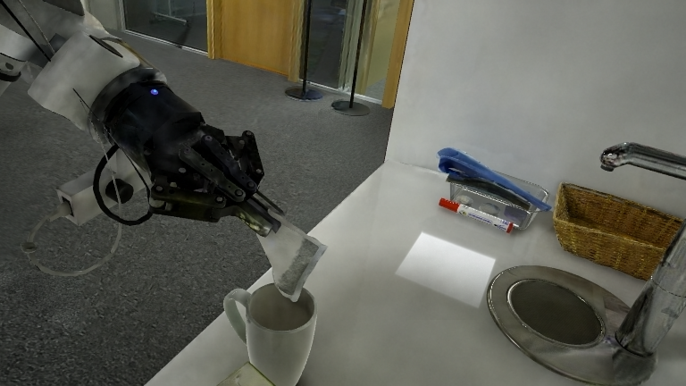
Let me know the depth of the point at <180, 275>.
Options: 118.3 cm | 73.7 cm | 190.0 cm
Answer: 190.0 cm
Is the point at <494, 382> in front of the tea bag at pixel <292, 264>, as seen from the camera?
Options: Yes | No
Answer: No
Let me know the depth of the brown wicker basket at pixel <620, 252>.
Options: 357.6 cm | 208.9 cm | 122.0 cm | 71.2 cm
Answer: 71.2 cm
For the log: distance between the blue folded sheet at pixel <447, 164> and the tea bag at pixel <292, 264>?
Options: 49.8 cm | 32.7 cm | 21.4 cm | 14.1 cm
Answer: 49.8 cm
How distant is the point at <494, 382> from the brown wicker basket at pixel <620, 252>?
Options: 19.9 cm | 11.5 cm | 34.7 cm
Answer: 34.7 cm
